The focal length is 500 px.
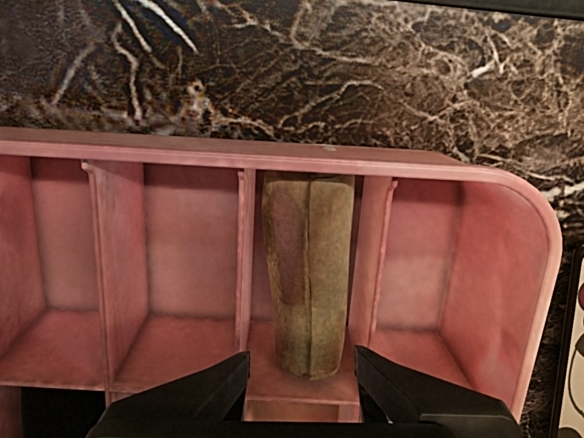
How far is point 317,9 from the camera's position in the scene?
24.1 centimetres

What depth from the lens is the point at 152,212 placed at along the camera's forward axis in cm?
27.5

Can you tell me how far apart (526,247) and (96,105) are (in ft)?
0.702

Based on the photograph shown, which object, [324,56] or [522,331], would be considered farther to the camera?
[324,56]

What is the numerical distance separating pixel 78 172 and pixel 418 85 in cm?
18.2

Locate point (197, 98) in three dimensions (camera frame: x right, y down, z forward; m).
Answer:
(-0.048, -0.061, 0.256)

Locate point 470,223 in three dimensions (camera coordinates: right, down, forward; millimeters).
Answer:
(91, 2, 257)

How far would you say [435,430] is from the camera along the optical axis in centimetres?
9.3

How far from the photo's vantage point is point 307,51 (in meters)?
0.247

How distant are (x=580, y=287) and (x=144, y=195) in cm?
23.8

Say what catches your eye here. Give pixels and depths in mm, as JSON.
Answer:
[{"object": "tan rolled cloth", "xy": [308, 286], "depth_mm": 223}]

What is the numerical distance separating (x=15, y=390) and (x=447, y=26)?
0.288m

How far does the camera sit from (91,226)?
27.8 cm

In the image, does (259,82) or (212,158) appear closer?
(212,158)

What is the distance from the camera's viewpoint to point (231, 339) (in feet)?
0.907

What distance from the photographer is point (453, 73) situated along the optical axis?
0.249 metres

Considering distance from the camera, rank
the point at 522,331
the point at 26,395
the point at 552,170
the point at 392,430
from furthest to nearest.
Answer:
the point at 552,170 > the point at 26,395 > the point at 522,331 > the point at 392,430

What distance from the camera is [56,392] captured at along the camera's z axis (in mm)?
241
